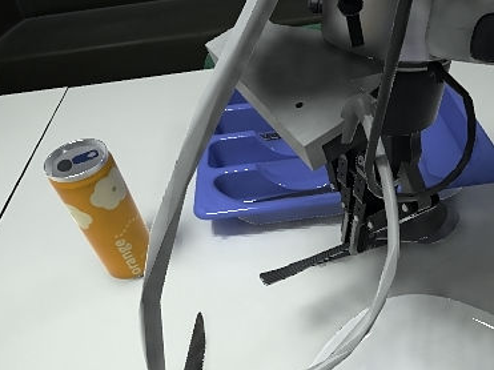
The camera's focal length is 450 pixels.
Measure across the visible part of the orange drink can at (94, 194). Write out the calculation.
Physical size ≈ 15.1 cm
Opposite edges: (68, 142), (135, 276)
Size in pixels = √((135 - 68)² + (276 - 142)²) = 150 px
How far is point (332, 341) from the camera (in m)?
0.37
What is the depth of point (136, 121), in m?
0.71
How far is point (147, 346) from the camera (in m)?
0.10
